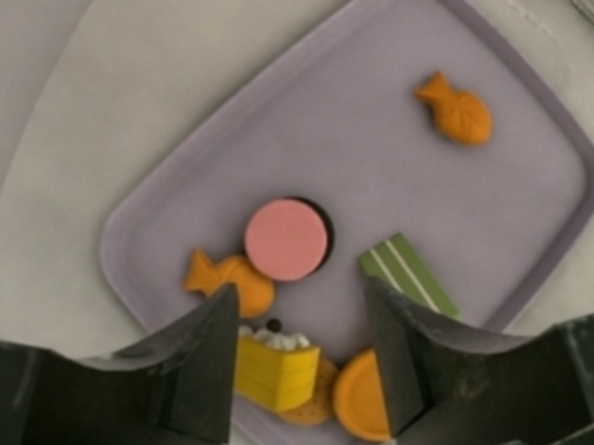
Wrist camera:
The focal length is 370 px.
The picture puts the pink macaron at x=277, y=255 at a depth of 20 centimetres.
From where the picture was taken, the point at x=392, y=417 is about 11 centimetres away.
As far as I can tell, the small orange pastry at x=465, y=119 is 20 centimetres from the camera.
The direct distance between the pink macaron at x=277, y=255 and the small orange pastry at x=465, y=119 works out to 14 centimetres.
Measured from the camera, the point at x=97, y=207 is 23 centimetres away.
